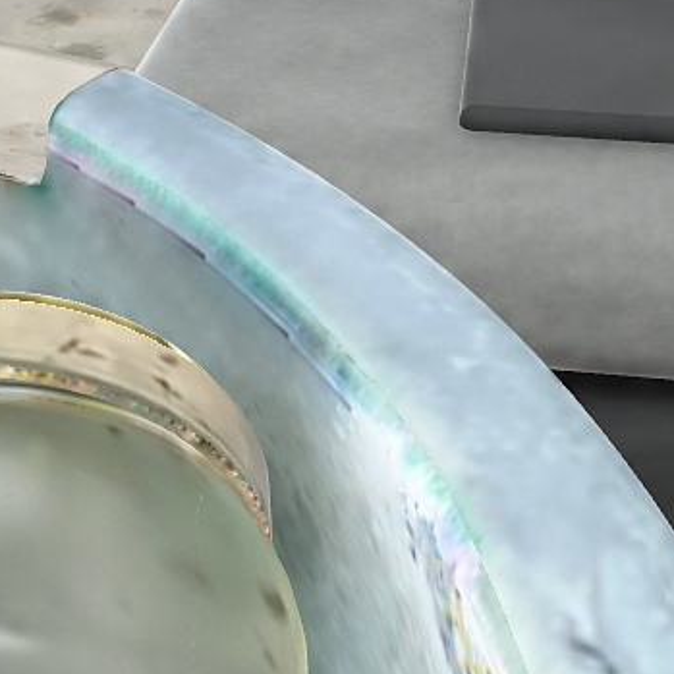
- How far away from the viewer does the spot at (236, 43) sit?
- 420 millimeters
- Give me the range from the camera to the spot at (429, 549).
- 152 millimeters
- I'd like the distance from the camera to the spot at (466, 118).
- 365 millimeters
